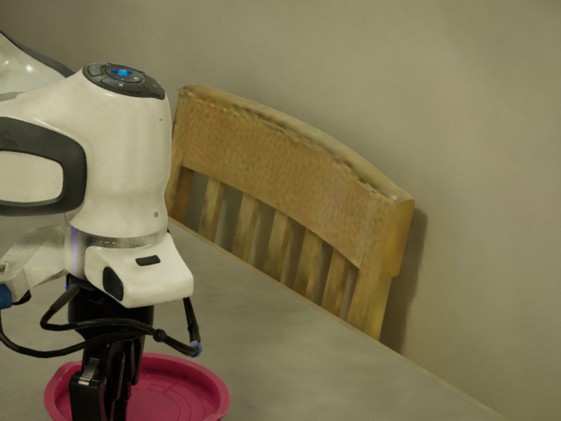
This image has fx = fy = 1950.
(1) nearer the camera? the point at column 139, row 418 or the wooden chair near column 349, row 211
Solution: The point at column 139, row 418 is in front.
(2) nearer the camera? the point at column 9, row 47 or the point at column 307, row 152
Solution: The point at column 9, row 47 is in front.
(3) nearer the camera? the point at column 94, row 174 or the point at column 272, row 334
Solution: The point at column 94, row 174 is in front.
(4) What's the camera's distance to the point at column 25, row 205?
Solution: Roughly 1.61 m.
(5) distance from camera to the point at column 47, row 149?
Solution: I'd say 1.59 m.
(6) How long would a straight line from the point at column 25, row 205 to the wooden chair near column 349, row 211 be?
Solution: It's about 0.69 m.
